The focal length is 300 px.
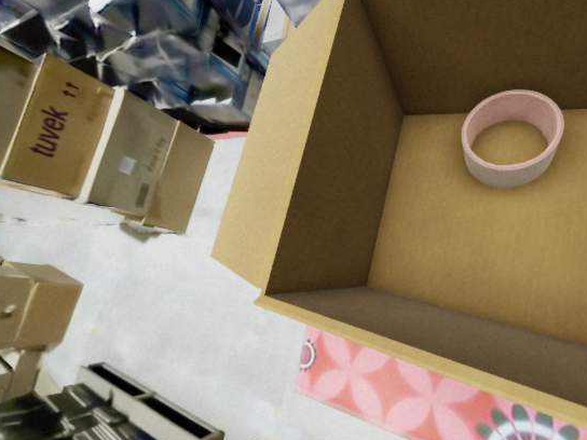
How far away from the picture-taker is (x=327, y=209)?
0.846 feet

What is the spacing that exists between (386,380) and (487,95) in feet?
1.089

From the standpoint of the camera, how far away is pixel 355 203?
0.300 m

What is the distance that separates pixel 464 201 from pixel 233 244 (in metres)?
0.250

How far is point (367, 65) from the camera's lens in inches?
11.02

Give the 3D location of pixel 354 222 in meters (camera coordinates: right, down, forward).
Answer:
(0.068, 0.003, 0.304)

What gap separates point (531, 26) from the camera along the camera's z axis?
215mm

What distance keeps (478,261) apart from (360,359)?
17.4 centimetres

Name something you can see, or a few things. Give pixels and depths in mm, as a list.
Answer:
- thin pink tape roll (543, 107): 255 mm

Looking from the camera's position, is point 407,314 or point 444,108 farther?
point 444,108

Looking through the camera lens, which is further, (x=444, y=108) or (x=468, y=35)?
(x=444, y=108)

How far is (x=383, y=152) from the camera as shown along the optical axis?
341 millimetres

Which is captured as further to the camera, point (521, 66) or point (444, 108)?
point (444, 108)

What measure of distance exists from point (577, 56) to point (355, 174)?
0.700 ft

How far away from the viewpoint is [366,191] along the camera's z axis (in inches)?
12.47

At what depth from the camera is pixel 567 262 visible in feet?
0.805

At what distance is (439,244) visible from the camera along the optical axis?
316mm

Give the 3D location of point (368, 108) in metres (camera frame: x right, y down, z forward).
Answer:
(0.080, -0.113, 0.294)
